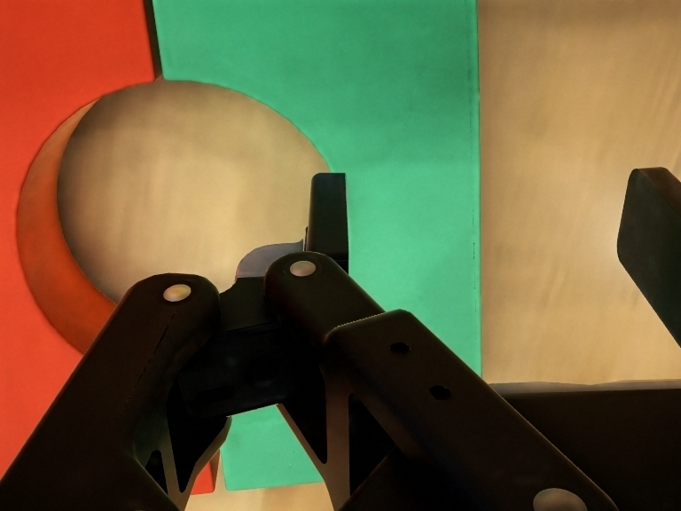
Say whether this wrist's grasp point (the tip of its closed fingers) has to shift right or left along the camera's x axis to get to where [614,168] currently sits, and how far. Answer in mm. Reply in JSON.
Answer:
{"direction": "right", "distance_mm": 53}

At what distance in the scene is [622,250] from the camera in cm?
16.5

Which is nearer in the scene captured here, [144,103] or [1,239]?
[1,239]

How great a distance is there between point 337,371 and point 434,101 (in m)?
0.106

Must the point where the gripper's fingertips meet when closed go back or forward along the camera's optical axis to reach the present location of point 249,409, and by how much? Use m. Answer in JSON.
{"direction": "back", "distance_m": 0.048}

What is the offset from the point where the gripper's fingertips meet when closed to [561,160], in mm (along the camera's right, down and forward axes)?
(37, -17, 65)

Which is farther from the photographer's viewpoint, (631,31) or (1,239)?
(631,31)

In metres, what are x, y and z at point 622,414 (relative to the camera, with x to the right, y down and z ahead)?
(0.034, 0.019, 0.092)

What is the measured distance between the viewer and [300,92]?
0.184m

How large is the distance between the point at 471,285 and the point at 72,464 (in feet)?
0.451

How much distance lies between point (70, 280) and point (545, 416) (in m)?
0.169

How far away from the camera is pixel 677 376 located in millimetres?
260

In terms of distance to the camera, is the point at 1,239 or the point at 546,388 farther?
the point at 1,239

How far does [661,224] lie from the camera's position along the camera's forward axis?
146mm

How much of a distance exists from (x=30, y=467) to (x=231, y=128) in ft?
0.506

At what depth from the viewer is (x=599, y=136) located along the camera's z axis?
232 millimetres

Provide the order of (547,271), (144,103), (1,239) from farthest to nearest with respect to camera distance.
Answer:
1. (547,271)
2. (144,103)
3. (1,239)

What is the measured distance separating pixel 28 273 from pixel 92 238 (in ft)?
0.113

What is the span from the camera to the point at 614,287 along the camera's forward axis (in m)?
0.248

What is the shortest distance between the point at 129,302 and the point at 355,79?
0.095m

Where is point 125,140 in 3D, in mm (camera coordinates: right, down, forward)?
(-62, -33, 224)

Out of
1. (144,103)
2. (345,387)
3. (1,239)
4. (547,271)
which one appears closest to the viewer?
(345,387)

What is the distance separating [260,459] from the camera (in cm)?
21.6

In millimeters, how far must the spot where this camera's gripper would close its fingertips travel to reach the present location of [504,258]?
79

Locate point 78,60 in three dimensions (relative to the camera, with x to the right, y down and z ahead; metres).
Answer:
(-0.061, -0.045, 0.180)

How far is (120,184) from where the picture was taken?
0.228 m

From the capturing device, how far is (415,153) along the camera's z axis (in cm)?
19.1
